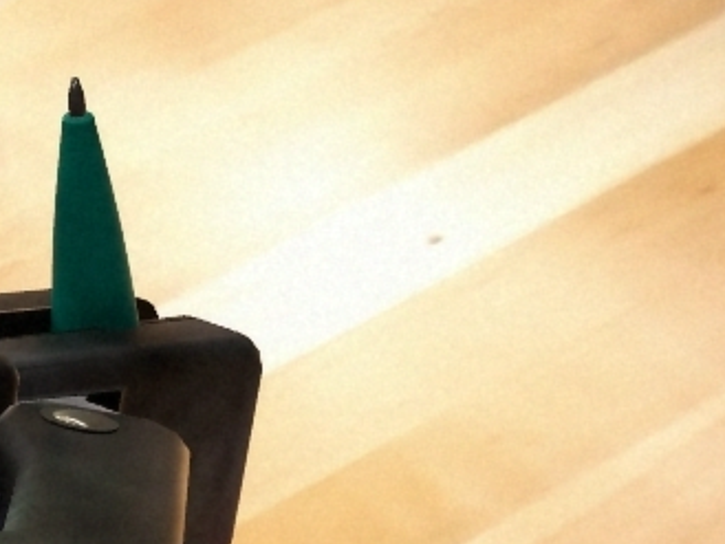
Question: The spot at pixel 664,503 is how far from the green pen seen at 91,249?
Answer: 8.4 inches.

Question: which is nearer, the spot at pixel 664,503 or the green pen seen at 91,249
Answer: The green pen seen at 91,249.

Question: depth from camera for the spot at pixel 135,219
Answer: 22.3 inches.

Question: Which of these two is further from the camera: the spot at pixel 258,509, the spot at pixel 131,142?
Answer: The spot at pixel 131,142.

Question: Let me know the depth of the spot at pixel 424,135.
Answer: 22.7 inches.

